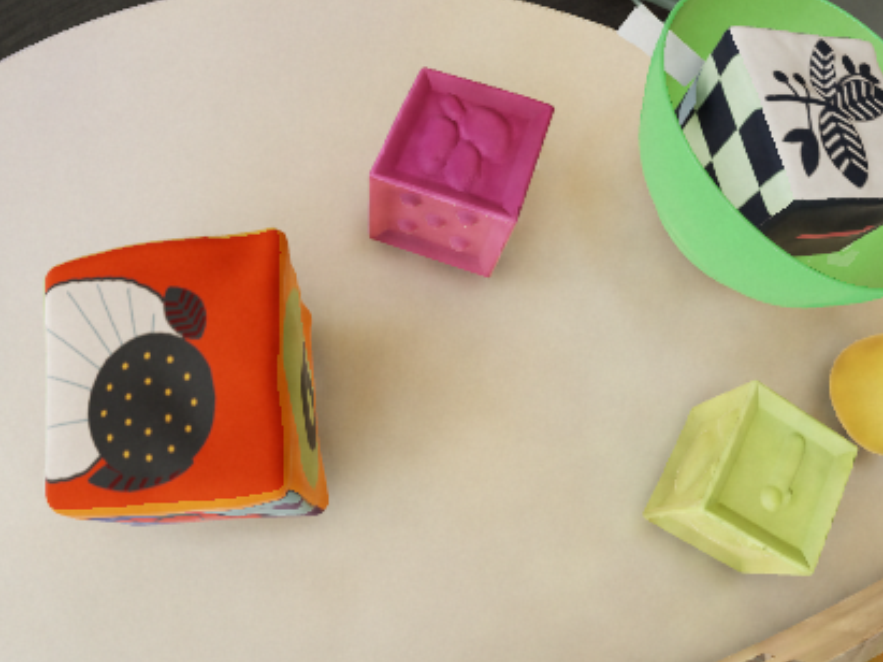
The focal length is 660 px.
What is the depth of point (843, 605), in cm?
26.1
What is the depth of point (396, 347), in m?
0.256
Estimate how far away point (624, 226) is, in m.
0.293
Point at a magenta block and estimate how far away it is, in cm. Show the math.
Position in the image: (456, 181)
Opposite edges: (382, 145), (526, 193)
Size in the image = sqrt((526 - 382)^2 + (193 - 145)^2) = 152 px
Actual size: about 5.3 cm
Depth = focal length * actual size / size in the image = 660 * 5.3 / 152 = 23.0 cm
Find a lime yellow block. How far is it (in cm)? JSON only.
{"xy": [789, 473], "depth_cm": 22.0}
